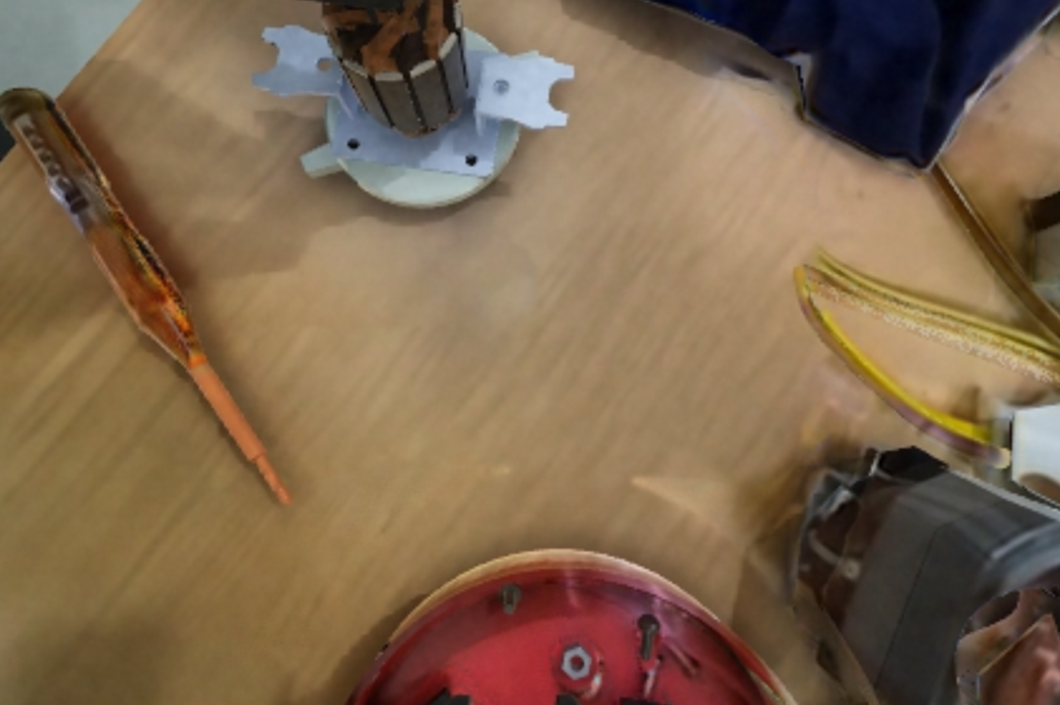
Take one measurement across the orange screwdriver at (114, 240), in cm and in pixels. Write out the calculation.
Actual size ≈ 13.8 cm
Endpoints: (13, 88), (291, 503)
Apparent size = √((291 − 13)² + (503 − 88)²) = 500 px
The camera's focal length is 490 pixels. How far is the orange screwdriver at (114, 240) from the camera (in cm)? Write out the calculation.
Depth = focal length × actual size / apparent size = 490 × 13.8 / 500 = 13.5 cm
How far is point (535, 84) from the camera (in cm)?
12.3
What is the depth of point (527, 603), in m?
0.124
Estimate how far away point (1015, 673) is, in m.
0.091
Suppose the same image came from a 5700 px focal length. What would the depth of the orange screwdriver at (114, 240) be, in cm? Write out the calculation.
Depth = focal length × actual size / apparent size = 5700 × 13.8 / 500 = 157.3 cm
